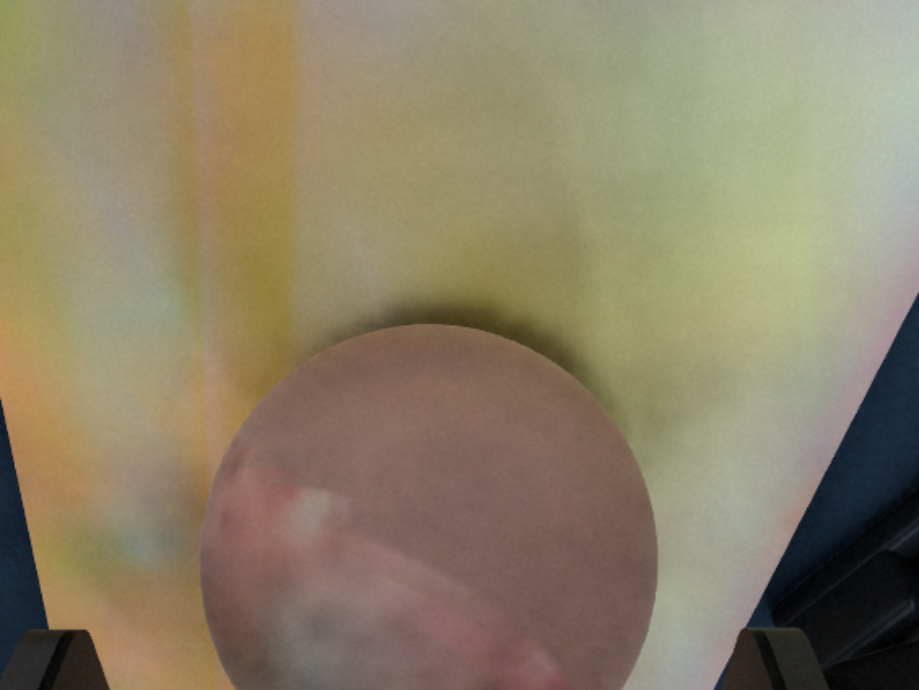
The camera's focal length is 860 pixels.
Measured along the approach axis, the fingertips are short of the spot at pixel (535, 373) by 1.1 cm.
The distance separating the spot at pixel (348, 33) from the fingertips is 8.2 cm.
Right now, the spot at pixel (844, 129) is 9.2 cm from the gripper tips.
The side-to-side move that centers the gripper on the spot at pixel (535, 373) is 1.6 cm to the right.
